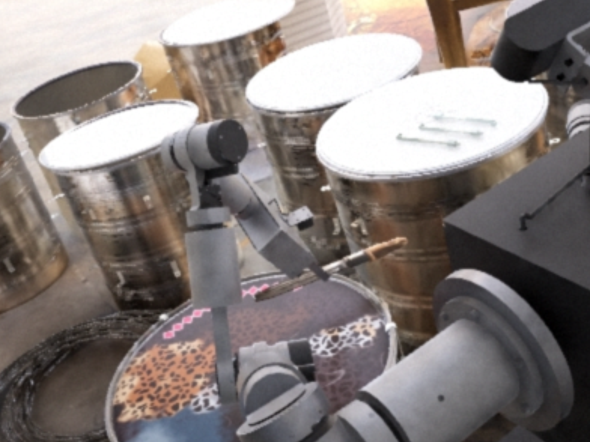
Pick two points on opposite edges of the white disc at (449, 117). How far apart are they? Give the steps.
Physical span ~ 46.9 cm
Endpoints: (317, 144), (547, 98)
Span in pixels = sqrt((547 - 317)**2 + (144 - 98)**2) = 235 px
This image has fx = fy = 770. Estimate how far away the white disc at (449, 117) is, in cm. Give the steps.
Depth = focal length * physical span / span in pixels = 770 * 46.9 / 235 = 153.7 cm
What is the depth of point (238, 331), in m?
1.15
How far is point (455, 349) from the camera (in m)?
0.64
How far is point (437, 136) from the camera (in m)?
1.49
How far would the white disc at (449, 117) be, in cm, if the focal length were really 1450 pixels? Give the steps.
Depth = focal length * physical span / span in pixels = 1450 * 46.9 / 235 = 289.4 cm
